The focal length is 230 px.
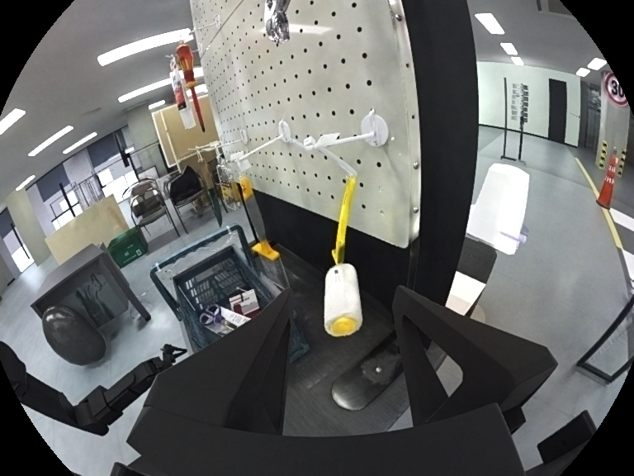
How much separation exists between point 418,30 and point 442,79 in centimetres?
6.0

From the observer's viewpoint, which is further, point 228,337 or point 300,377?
point 300,377

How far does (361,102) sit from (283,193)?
26.5 centimetres

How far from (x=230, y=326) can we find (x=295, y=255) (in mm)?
322

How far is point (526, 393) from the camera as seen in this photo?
1.33 inches

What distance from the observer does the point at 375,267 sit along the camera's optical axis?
0.425 metres

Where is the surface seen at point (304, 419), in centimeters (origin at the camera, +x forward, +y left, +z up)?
(32.5, 2.3, -31.9)

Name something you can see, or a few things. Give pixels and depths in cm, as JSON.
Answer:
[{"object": "yellow handled paint roller", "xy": [341, 294], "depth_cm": 23.7}, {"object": "scissors", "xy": [229, 321], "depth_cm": 51.9}, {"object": "blue basket", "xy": [194, 340], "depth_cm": 38.0}]

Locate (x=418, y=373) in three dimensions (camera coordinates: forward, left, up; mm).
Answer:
(79, -42, -56)

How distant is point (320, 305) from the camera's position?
0.557 meters

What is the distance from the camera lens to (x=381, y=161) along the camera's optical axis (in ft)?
0.756

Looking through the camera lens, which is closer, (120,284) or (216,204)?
(216,204)

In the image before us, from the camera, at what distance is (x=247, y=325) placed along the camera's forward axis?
0.210 ft

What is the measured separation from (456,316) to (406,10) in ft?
0.916

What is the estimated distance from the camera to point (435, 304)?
0.077 meters

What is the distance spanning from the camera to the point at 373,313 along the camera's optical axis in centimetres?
50.5

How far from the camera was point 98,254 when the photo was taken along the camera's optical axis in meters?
1.175

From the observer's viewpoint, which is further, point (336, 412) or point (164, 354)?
point (164, 354)
